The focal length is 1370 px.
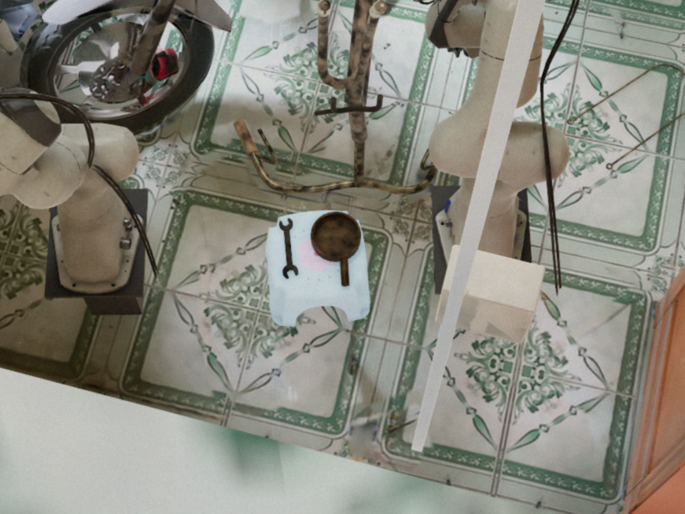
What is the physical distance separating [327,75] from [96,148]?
562 mm

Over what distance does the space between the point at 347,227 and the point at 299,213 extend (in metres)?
0.112

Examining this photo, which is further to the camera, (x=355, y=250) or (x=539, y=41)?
(x=355, y=250)

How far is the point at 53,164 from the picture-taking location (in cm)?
222.5

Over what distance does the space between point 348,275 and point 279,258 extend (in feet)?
0.512

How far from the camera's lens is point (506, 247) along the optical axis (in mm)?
2723

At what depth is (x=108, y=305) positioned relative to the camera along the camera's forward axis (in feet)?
9.851

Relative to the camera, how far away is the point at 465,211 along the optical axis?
8.850 feet

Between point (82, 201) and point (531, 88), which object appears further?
point (82, 201)

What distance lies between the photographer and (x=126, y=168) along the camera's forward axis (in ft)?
8.133

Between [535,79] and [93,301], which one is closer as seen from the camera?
[535,79]

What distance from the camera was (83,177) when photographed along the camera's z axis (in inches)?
93.23

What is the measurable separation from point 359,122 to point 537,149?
1.827ft

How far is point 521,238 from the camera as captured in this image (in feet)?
9.021

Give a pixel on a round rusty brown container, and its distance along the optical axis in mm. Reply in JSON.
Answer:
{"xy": [331, 232], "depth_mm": 2994}

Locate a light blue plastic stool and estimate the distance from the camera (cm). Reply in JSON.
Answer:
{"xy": [299, 293], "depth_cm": 294.7}

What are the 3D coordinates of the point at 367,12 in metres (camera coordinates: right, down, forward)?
(0.052, -0.501, 2.812)

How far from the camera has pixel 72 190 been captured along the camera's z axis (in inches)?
90.05

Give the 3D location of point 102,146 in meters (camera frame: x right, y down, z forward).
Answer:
(-0.431, -0.199, 2.456)
